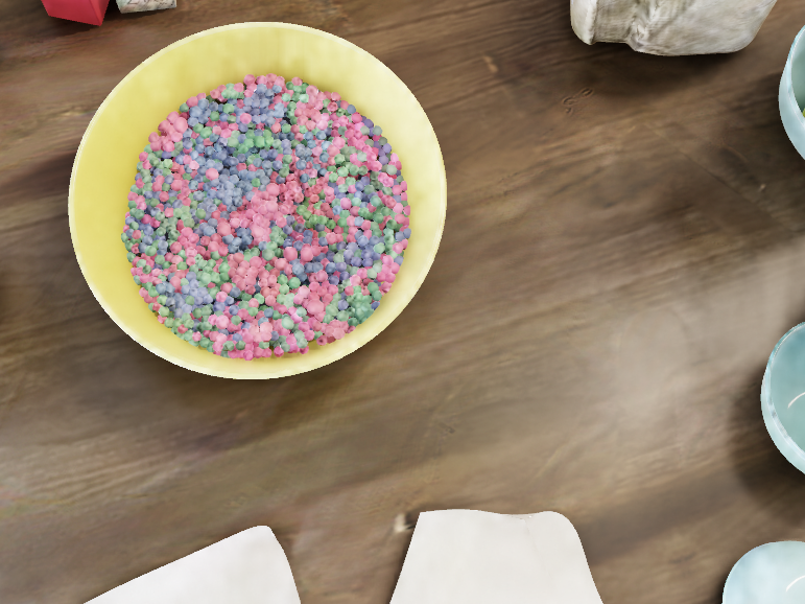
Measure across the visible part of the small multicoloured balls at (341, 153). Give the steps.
Physical size ~ 3.8 cm
Opposite edges: (317, 170), (381, 128)
Apparent size = sqrt((381 - 317)**2 + (170 - 128)**2) = 77 px
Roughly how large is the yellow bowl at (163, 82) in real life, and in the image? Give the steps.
Physical size ~ 17.5 cm
Opposite edges: (69, 200), (446, 200)
Apparent size = 446 - 69 = 377 px
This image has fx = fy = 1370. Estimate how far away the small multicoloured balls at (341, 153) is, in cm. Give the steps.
Depth = focal length * physical size / apparent size = 1370 * 3.8 / 77 = 67.6 cm
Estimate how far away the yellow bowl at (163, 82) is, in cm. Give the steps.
Depth = focal length * physical size / apparent size = 1370 * 17.5 / 377 = 63.6 cm
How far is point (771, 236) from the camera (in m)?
0.69
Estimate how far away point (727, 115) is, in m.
0.71
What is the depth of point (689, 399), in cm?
66.5
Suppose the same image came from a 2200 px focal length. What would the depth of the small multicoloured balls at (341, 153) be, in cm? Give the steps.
Depth = focal length * physical size / apparent size = 2200 * 3.8 / 77 = 108.6 cm
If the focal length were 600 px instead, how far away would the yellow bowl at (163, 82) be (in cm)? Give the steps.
Depth = focal length * physical size / apparent size = 600 * 17.5 / 377 = 27.9 cm
